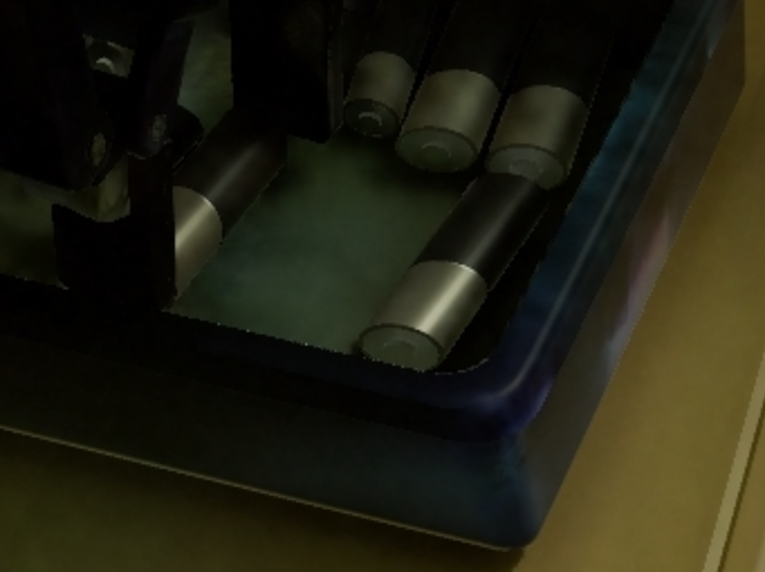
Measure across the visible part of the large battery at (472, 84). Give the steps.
Real size ≈ 1.6 cm
Opposite edges: (428, 66), (499, 96)
Size in the image = √((499 − 428)² + (96 − 66)²) = 77 px
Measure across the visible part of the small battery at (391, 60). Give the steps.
Real size ≈ 1.2 cm
Opposite edges: (361, 50), (416, 69)
Size in the image = √((416 − 361)² + (69 − 50)²) = 58 px
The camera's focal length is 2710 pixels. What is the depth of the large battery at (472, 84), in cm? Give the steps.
Depth = focal length × real size / size in the image = 2710 × 1.6 / 77 = 56.3 cm
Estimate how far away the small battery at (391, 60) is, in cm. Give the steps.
Depth = focal length × real size / size in the image = 2710 × 1.2 / 58 = 56.1 cm
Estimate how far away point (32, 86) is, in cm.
41.0
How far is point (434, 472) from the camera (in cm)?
43.0
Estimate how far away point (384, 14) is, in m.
0.550
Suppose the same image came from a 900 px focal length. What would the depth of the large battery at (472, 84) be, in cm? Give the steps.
Depth = focal length × real size / size in the image = 900 × 1.6 / 77 = 18.7 cm
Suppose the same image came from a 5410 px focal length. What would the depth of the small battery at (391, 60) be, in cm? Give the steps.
Depth = focal length × real size / size in the image = 5410 × 1.2 / 58 = 111.9 cm
